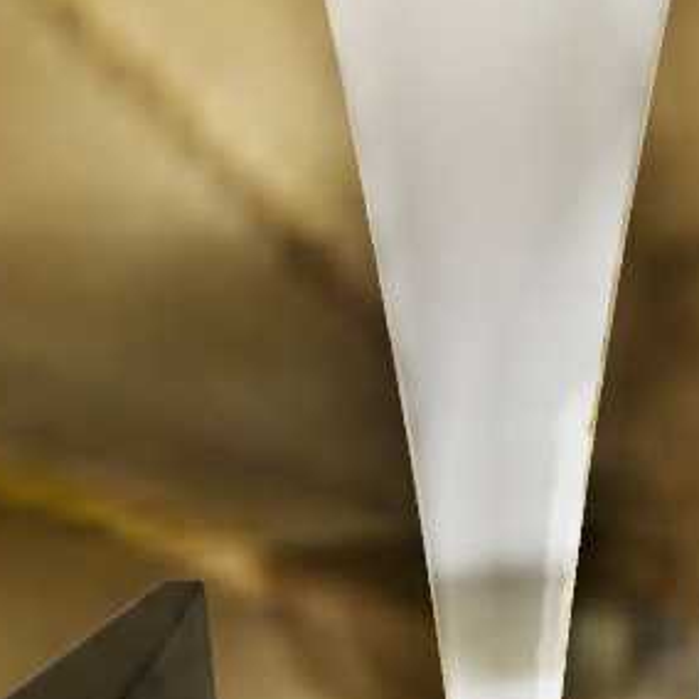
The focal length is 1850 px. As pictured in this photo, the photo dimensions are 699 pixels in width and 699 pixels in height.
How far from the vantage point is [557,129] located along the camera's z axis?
84 millimetres

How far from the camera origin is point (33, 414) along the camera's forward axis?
12.0 centimetres

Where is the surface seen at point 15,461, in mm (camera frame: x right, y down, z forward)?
(-22, 7, 123)

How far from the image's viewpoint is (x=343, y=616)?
0.130m

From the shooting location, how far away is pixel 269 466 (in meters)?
0.122

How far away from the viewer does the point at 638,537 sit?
4.86 inches

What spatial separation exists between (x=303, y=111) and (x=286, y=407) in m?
0.022

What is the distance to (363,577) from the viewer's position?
0.127 metres

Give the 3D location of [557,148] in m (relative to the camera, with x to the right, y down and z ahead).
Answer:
(0.010, -0.009, 0.085)

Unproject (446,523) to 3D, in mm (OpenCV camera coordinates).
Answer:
(6, 10, 107)

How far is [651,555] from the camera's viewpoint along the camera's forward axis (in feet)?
0.408

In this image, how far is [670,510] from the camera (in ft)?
0.399

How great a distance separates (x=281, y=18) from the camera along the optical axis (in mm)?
101
